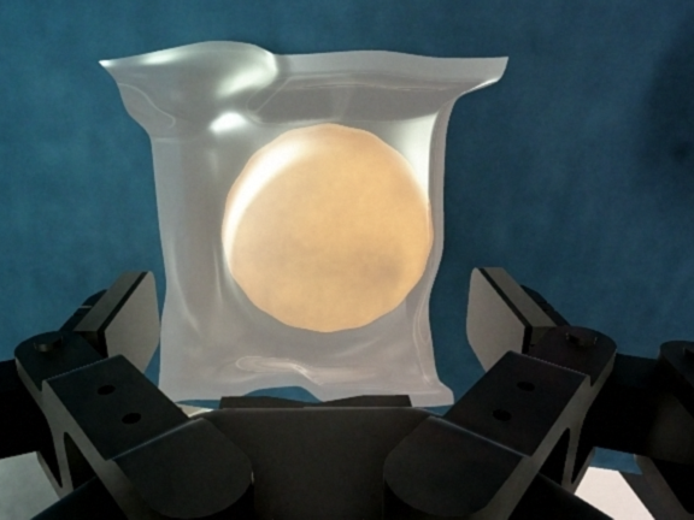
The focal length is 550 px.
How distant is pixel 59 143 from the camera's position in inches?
7.21

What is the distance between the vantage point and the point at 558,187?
0.661ft

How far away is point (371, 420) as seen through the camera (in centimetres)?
8.3

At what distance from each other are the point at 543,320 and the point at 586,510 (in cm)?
5.3

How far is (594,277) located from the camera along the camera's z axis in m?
0.215

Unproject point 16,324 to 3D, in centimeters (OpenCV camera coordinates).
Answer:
(-13.0, 2.5, 20.5)

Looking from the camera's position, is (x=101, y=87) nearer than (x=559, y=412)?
No

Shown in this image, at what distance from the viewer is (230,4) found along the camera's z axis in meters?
0.173

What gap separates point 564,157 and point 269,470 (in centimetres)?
16.5

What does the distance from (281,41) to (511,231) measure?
0.347 ft

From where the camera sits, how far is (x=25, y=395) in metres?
0.096

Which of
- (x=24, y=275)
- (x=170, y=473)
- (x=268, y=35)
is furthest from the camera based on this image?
(x=24, y=275)

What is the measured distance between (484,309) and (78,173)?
14.4cm

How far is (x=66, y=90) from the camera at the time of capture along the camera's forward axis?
177mm

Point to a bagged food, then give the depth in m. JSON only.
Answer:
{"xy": [294, 147], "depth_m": 0.161}

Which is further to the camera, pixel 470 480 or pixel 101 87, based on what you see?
pixel 101 87

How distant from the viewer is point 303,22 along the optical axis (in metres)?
0.176

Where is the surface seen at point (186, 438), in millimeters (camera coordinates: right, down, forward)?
(-19, 22, 65)
